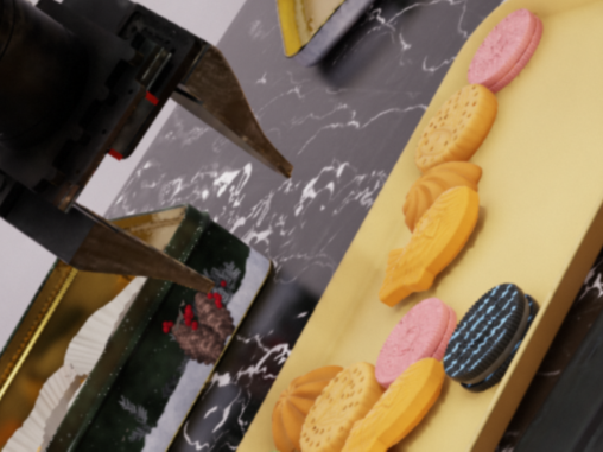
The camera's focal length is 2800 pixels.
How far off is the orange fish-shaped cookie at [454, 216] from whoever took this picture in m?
1.23 meters
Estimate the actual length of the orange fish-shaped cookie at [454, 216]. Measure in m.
0.07 meters
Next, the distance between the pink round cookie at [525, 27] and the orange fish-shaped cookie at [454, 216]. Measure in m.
0.13 meters
